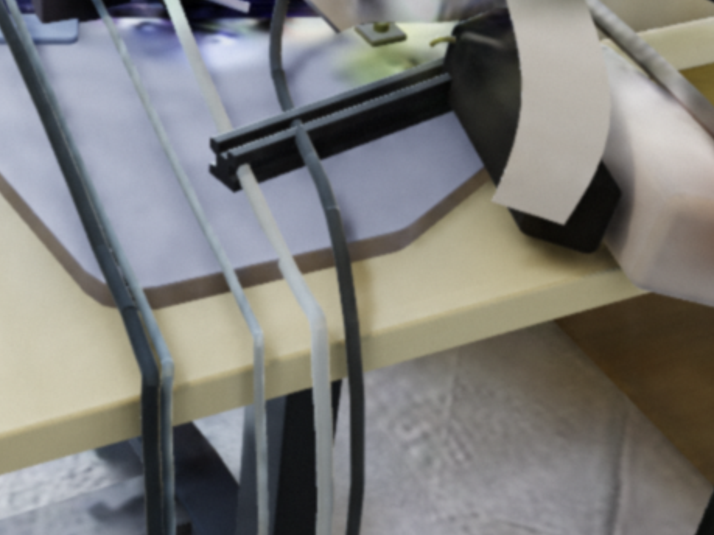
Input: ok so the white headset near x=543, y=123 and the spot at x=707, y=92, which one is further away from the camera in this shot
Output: It would be the spot at x=707, y=92.
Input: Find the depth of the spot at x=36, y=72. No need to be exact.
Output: About 0.66 meters.
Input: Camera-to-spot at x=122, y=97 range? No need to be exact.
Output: Close to 0.68 meters.
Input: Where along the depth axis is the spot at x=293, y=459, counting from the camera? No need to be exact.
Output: It's about 1.09 meters away.
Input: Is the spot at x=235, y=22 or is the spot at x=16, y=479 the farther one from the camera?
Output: The farther one is the spot at x=16, y=479.
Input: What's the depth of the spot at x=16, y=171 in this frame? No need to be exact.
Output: It's roughly 0.62 meters from the lens.
